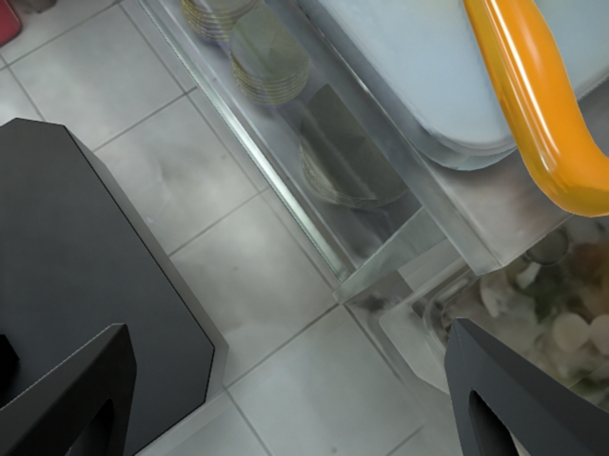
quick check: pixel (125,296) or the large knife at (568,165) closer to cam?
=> the large knife at (568,165)
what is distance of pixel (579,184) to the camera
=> around 21.1cm
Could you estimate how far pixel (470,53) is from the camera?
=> around 25.5cm
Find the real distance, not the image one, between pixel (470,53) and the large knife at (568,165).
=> around 8.1cm
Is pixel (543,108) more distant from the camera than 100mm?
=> yes
